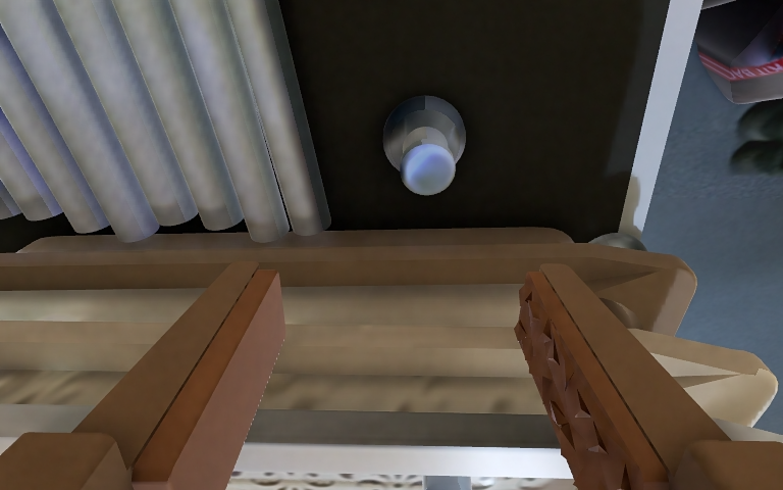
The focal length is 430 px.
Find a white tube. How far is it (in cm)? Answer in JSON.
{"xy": [270, 90], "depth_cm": 15.3}
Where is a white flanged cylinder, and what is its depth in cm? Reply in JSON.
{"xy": [418, 152], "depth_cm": 14.7}
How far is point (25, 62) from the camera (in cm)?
15.0
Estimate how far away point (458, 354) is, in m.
0.114
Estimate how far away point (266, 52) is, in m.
0.146
